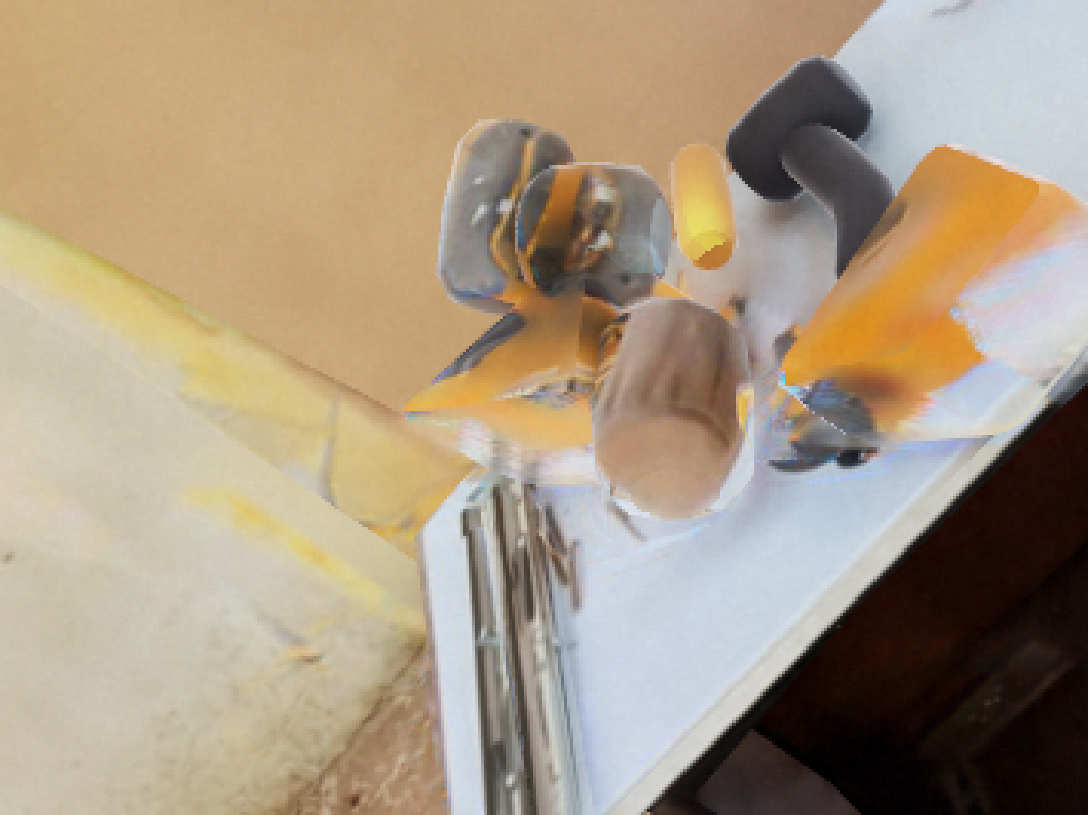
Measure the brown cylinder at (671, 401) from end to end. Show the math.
Actual size ≈ 11.0 cm
Edges: (671, 297), (671, 520)
Apparent size = 520 - 297 = 223 px
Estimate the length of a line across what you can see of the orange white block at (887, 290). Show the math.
Actual size ≈ 13.7 cm
Edges: (819, 416), (966, 147)
Apparent size = √((966 - 819)² + (416 - 147)²) = 307 px
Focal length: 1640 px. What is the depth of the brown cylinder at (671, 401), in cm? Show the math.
Depth = focal length · actual size / apparent size = 1640 · 11.0 / 223 = 80.9 cm
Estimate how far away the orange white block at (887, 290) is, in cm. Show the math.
Depth = focal length · actual size / apparent size = 1640 · 13.7 / 307 = 73.2 cm
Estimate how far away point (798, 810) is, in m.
1.062
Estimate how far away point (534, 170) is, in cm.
90.2
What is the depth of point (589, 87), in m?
1.351
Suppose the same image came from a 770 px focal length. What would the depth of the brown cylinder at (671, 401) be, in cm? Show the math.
Depth = focal length · actual size / apparent size = 770 · 11.0 / 223 = 38.0 cm
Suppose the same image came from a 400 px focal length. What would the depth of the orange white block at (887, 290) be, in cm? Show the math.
Depth = focal length · actual size / apparent size = 400 · 13.7 / 307 = 17.9 cm
